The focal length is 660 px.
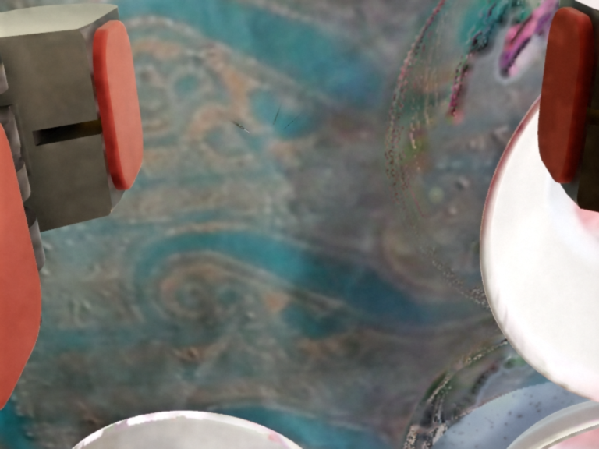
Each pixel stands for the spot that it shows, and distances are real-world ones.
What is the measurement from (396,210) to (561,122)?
13.6 cm

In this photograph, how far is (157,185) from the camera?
26.6cm

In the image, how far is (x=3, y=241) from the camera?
0.08 metres

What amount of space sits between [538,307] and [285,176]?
110mm

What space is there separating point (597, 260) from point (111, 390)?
22.4cm

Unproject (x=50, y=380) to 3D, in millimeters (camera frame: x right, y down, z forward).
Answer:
(-116, 73, 309)

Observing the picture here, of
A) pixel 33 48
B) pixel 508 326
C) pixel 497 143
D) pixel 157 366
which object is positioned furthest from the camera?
pixel 157 366

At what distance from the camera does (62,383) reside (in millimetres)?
310

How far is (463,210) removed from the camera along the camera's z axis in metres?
0.27

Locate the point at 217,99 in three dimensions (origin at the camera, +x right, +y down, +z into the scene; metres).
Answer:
(-0.031, -0.047, 0.250)

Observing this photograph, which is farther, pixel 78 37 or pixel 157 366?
pixel 157 366

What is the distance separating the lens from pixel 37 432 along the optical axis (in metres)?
0.32

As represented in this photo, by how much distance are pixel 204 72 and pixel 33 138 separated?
0.13 meters

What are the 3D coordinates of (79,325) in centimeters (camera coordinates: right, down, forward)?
(-9.8, 4.5, 29.5)

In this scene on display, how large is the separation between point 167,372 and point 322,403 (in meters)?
0.07

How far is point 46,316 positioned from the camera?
292mm

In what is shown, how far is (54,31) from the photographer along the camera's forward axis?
4.74 inches

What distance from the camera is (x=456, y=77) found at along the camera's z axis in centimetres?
24.7

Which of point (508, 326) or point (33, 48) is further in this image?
point (508, 326)

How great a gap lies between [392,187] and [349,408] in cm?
11.7

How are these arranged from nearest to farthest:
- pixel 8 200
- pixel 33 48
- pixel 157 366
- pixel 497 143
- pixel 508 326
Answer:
pixel 8 200 → pixel 33 48 → pixel 508 326 → pixel 497 143 → pixel 157 366

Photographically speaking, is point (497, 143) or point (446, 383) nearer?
point (497, 143)

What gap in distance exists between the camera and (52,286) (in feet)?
0.94
